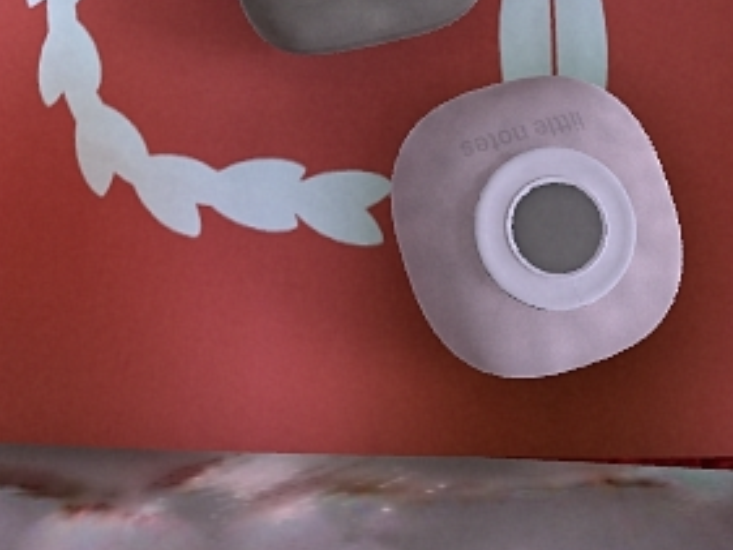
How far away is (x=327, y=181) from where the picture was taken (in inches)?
6.90

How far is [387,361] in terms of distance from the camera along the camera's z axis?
0.170 metres

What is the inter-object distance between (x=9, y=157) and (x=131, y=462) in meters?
0.073

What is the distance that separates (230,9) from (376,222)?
0.190 ft

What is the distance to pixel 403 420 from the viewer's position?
168 mm

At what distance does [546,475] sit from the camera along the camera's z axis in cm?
16.3

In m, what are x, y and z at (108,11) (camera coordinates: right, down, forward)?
(-0.058, -0.060, 0.184)

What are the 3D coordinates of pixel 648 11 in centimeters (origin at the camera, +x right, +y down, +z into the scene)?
(6.0, -5.8, 17.6)

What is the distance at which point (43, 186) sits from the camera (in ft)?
0.588

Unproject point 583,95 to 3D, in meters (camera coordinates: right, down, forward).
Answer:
(0.038, -0.032, 0.149)

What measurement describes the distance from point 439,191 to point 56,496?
0.094 meters

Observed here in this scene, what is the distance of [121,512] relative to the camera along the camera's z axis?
155mm

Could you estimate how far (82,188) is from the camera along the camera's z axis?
0.179m

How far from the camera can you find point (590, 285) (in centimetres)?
14.1

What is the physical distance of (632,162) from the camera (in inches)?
5.73

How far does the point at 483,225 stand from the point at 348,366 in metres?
0.045
